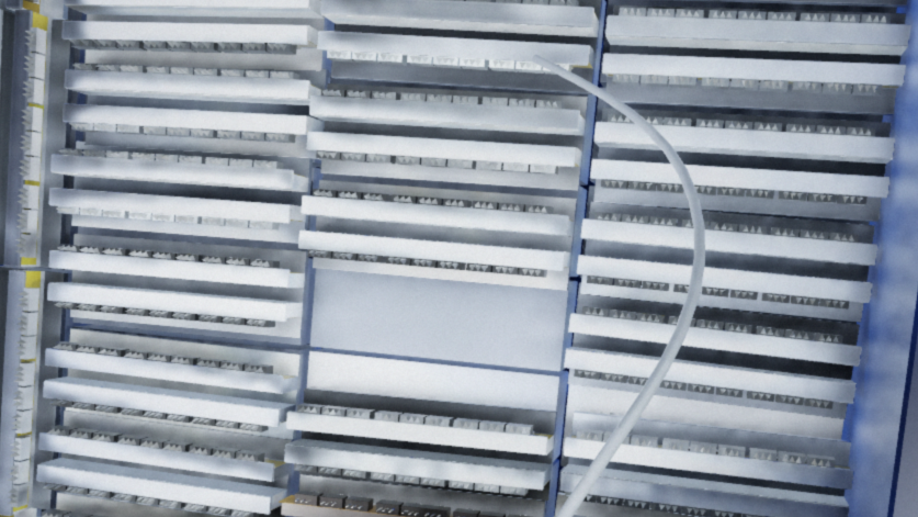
The estimated length of the heat sink at (443, 237) is 4 inches.
The z-distance from the camera to the heat sink at (443, 237) is 23 inches.
